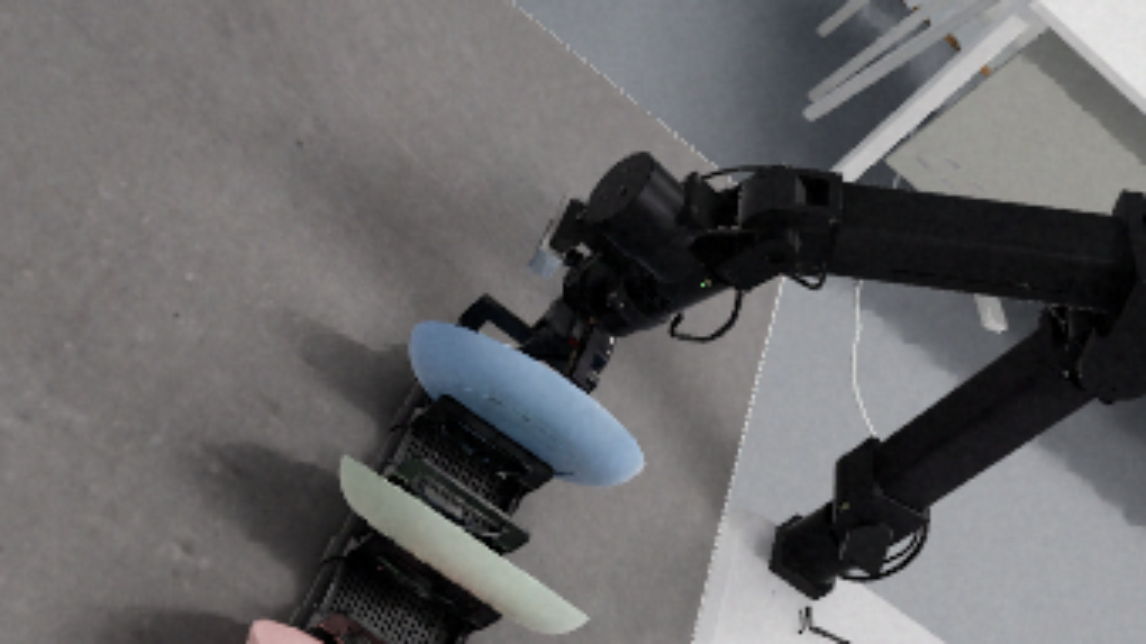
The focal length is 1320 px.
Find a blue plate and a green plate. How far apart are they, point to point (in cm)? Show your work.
Blue plate: pixel (578, 453), depth ≈ 91.7 cm
Green plate: pixel (362, 490), depth ≈ 82.7 cm
Difference in the image plane ≈ 13.8 cm
Depth difference = 91.7 - 82.7 = 9.0 cm
Total distance = √(difference in the image plane² + depth difference²) = √(13.8² + 9.0²) = 16.5 cm
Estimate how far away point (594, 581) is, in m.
1.060
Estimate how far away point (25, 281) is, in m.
0.900
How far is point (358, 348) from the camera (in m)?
1.040
